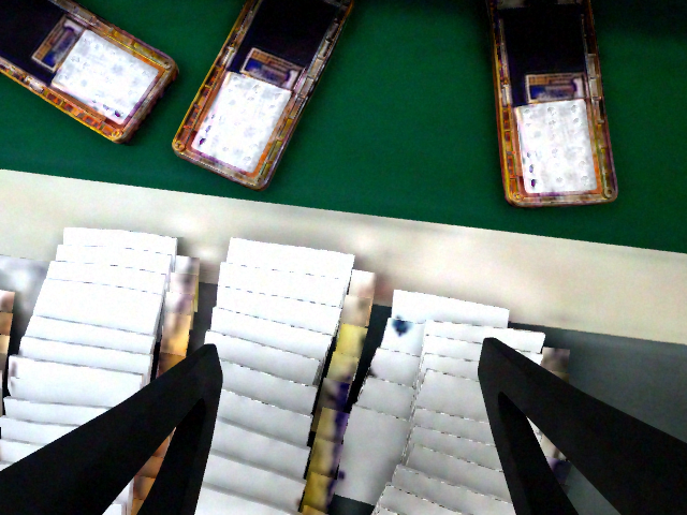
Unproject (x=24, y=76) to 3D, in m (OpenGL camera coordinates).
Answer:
(-0.170, 0.096, -0.208)

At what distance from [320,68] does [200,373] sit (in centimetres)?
16.9

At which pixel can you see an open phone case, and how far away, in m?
(552, 73), 0.203 m

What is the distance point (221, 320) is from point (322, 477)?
84mm

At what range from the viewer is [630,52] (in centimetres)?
21.4

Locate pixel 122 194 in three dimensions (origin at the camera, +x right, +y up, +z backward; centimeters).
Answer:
(-11.4, 3.2, -20.1)

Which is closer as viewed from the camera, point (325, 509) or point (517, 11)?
point (325, 509)

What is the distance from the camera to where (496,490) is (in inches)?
6.60

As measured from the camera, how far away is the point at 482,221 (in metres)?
0.20

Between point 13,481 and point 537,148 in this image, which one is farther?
point 537,148

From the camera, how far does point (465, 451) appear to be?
17.0cm

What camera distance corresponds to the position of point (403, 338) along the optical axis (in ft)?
0.60

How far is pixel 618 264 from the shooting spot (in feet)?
0.63

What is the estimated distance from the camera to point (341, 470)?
178 mm

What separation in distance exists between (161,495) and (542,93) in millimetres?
230

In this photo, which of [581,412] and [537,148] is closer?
[581,412]

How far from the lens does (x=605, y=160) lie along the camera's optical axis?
19.9cm

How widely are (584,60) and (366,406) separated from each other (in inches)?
8.22
